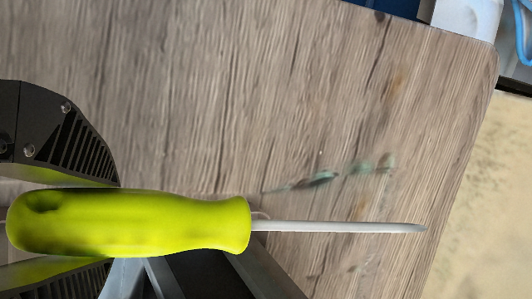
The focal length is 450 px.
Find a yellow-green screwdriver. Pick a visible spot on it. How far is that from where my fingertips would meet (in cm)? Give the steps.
Where the fingertips would meet: at (85, 220), depth ≈ 17.7 cm
Yellow-green screwdriver: at (137, 218), depth ≈ 16.7 cm
Ahead = object depth - fingertip depth = 16.7 - 17.7 = -1.0 cm
Right of the fingertips ≈ 2.3 cm
Down from the fingertips ≈ -0.3 cm
Straight-line distance = √(ahead² + right² + down²) = √((-1.0)² + 2.3² + (-0.3)²) = 2.5 cm
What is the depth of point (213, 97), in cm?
32.7
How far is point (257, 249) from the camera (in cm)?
33.6
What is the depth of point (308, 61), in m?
0.35
